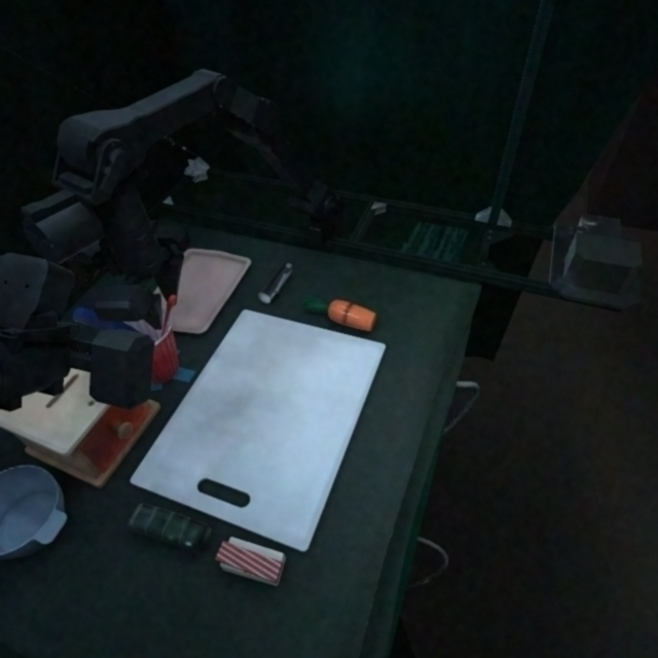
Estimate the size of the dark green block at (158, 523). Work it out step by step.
Physical size ≈ 10.7 cm
Edges: (131, 514), (208, 540)
Size in the image = sqrt((208 - 131)^2 + (540 - 514)^2) = 81 px
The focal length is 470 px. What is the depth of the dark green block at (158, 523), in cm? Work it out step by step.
Depth = focal length * physical size / size in the image = 470 * 10.7 / 81 = 62.1 cm
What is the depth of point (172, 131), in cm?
57.6
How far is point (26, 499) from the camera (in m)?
0.670
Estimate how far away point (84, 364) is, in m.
0.393
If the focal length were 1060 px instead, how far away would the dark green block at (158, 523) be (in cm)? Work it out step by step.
Depth = focal length * physical size / size in the image = 1060 * 10.7 / 81 = 140.0 cm
